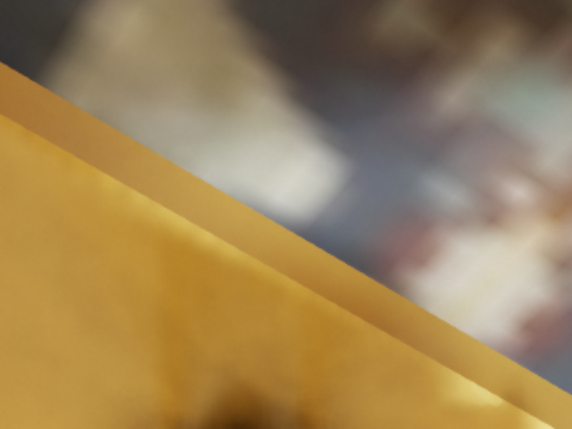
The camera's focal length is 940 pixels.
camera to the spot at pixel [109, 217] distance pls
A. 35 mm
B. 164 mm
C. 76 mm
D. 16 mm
B.
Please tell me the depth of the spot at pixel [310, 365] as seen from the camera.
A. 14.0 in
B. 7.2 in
B.
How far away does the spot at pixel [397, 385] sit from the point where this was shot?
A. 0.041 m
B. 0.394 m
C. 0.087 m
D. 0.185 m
D.
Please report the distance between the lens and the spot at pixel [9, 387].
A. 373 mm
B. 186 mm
B.
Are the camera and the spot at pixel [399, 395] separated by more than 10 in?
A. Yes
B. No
B.
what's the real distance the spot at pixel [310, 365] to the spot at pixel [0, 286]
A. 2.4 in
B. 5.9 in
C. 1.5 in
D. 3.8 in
A.
